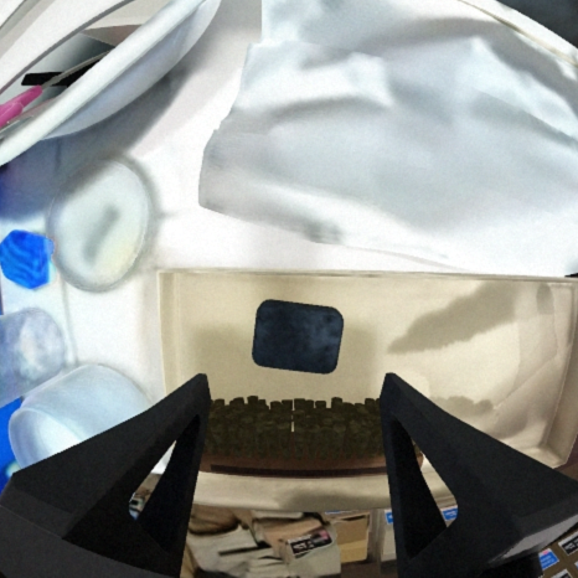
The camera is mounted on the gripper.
**Question:** Ignore everything else; how wide is the small dark sponge in centimeters?
**Answer:** Looks like 4.8 centimetres.

**Question:** Depth of the clear bottle at x=30, y=341 from the viewer in centimeters?
**Answer:** Approximately 16.3 centimetres.

